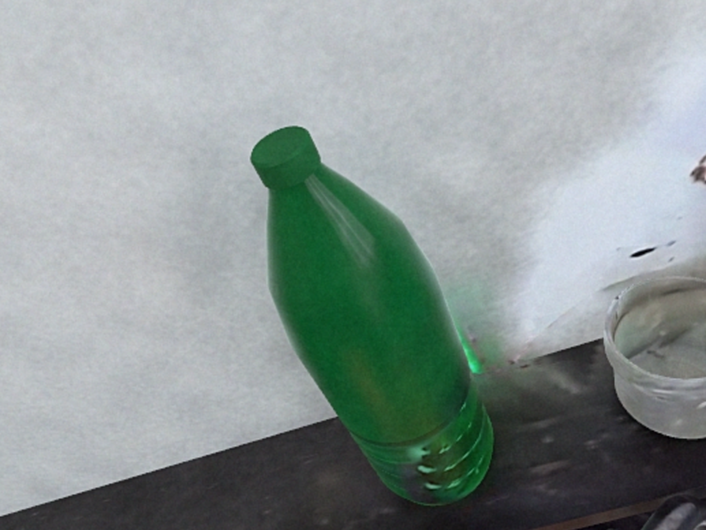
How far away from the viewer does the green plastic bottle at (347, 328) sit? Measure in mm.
294
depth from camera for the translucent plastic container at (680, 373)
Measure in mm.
443
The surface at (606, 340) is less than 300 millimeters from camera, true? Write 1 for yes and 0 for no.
0
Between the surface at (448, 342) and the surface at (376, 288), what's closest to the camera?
surface at (376, 288)
